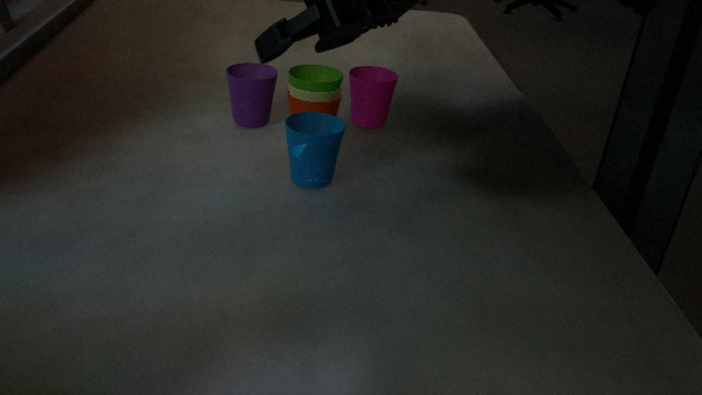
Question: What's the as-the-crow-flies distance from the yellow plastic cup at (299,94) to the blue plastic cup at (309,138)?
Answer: 4.8 inches

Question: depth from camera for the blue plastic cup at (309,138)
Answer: 33.3 inches

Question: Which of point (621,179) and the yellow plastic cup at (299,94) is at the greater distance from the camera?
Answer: Point (621,179)

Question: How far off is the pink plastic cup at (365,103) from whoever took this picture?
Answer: 41.8 inches

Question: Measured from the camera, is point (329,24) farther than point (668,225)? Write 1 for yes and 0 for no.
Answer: 0

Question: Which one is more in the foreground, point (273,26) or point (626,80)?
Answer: Point (273,26)

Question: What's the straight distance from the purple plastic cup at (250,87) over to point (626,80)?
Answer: 25.1 inches

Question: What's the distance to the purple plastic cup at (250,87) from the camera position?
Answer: 39.6 inches

